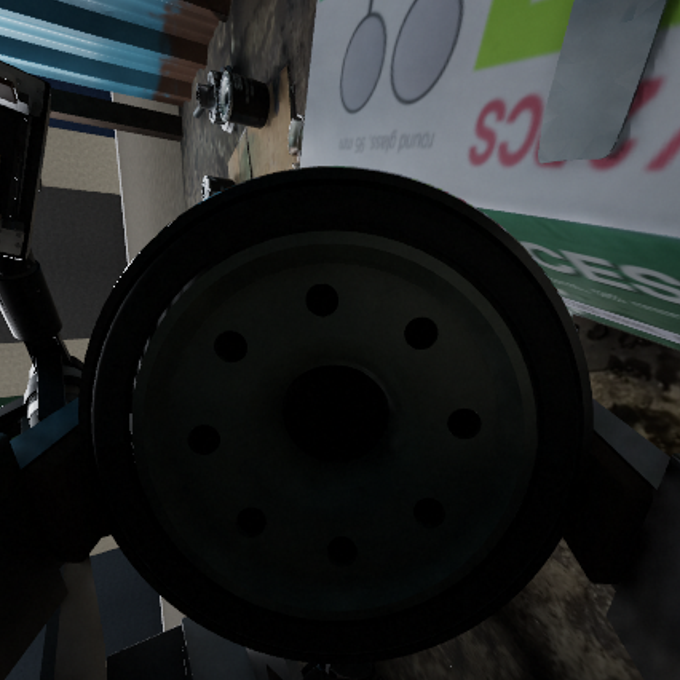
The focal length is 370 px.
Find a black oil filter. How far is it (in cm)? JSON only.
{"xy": [313, 426], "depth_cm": 7.5}
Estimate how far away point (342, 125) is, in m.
0.20
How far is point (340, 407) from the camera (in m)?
0.09
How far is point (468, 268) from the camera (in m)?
0.04
